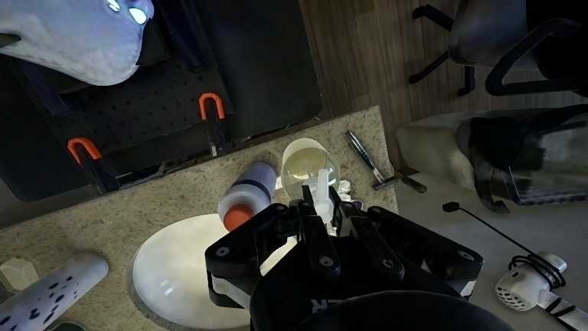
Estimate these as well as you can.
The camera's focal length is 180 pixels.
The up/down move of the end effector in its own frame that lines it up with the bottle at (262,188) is 0.018 m down.
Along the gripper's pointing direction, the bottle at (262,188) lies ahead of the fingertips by 0.062 m.
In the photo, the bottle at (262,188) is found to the left of the gripper.
